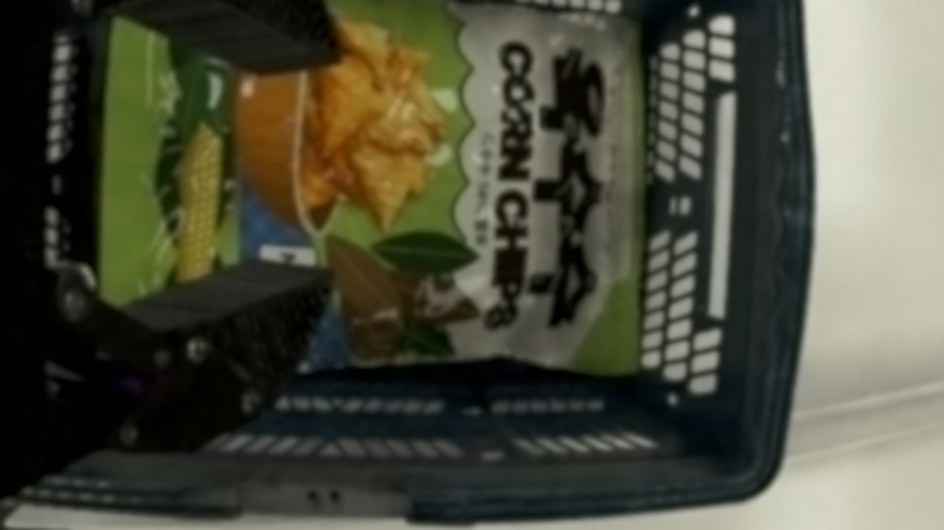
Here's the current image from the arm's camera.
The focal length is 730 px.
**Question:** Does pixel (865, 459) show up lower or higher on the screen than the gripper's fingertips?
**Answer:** lower

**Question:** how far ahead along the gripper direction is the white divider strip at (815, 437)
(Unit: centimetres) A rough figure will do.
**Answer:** 21

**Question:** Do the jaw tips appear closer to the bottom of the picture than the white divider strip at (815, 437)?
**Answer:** no

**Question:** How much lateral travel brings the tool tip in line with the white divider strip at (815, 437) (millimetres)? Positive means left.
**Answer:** -197

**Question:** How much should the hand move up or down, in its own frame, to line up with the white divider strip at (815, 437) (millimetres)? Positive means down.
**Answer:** 146

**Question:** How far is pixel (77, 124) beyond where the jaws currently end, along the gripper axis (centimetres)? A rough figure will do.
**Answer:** 10

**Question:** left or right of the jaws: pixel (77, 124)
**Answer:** left

